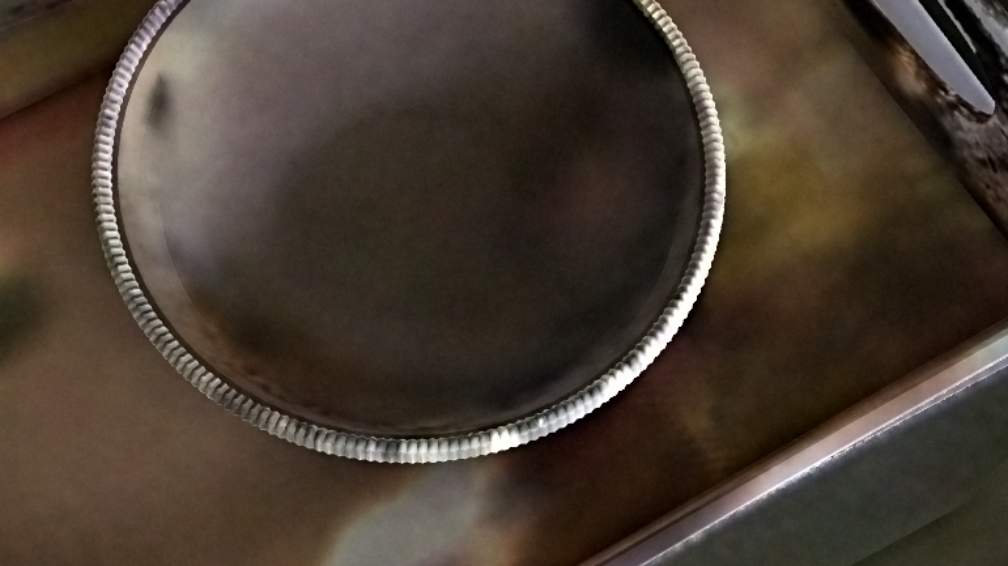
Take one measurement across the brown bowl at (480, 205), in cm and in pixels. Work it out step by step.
Actual size ~ 25.1 cm
Edge pixels: (91, 177), (725, 177)
Apparent size = 725 - 91 = 634 px
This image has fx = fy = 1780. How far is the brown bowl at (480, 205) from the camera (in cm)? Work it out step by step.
Distance from the camera = focal length * actual size / apparent size = 1780 * 25.1 / 634 = 70.5 cm
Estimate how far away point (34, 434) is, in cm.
72.5
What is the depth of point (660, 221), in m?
0.719
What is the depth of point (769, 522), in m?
0.781
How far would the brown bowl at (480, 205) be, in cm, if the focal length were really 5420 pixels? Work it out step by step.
Distance from the camera = focal length * actual size / apparent size = 5420 * 25.1 / 634 = 214.6 cm
